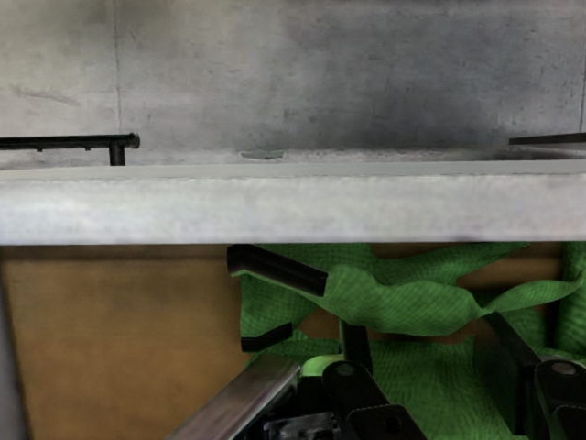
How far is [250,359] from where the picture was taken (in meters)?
0.18

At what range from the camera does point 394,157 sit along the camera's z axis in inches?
25.42

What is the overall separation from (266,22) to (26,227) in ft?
1.94

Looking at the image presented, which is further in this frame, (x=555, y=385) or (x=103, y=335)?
(x=103, y=335)

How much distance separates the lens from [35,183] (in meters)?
0.10

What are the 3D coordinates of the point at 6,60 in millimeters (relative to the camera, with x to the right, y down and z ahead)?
(-386, -214, 659)

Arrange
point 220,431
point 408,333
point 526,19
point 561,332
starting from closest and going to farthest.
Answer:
1. point 220,431
2. point 408,333
3. point 561,332
4. point 526,19

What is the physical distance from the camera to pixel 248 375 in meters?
0.11

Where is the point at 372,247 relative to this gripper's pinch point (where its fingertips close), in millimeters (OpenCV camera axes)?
(-14, -30, 8)

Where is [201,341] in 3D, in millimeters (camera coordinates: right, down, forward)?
(-34, 46, 182)

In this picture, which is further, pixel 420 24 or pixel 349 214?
pixel 420 24

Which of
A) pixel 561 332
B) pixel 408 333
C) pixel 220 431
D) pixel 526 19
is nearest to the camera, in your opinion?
pixel 220 431

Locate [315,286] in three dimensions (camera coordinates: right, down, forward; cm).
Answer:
(0.6, 1.7, 12.3)

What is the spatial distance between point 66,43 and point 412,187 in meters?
0.69

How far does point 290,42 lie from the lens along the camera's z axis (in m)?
0.63

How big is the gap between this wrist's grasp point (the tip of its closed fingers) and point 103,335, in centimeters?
11.5

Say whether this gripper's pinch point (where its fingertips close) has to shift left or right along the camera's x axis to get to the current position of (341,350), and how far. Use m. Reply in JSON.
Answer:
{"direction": "left", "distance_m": 0.028}

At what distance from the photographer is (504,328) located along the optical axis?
14.2 cm

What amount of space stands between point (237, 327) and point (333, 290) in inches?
2.64

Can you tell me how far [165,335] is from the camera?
18.3 cm

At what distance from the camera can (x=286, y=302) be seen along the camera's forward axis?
171 millimetres

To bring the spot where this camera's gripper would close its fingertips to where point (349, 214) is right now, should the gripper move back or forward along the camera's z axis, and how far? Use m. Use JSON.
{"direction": "back", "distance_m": 0.068}

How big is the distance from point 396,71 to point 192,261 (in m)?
0.53

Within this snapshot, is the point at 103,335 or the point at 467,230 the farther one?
the point at 103,335

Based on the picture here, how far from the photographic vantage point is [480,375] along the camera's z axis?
0.507 ft

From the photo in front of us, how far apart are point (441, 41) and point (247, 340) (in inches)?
22.33

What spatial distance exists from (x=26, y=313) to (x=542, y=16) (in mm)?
667
